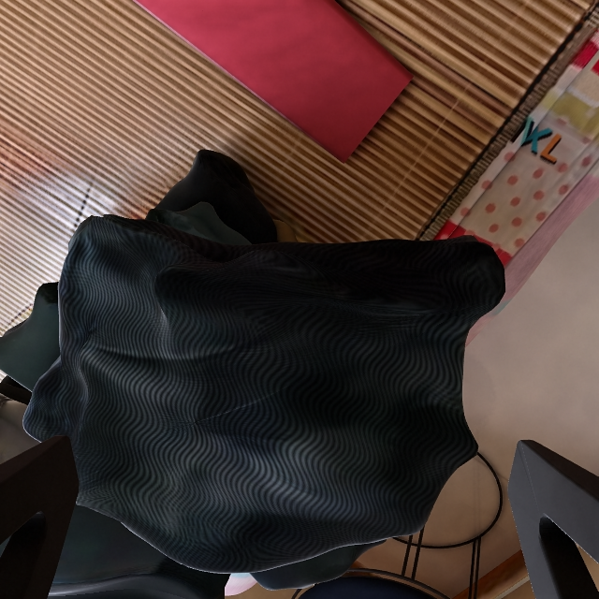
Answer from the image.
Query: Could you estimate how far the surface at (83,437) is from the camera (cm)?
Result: 36.1 centimetres.
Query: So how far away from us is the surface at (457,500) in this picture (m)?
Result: Close to 1.238 metres.
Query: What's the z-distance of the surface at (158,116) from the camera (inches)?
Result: Approximately 18.9 inches.
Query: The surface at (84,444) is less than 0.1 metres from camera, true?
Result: no
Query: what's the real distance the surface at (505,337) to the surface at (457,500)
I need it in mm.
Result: Close to 424 millimetres.
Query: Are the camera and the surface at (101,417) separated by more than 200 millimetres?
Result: yes
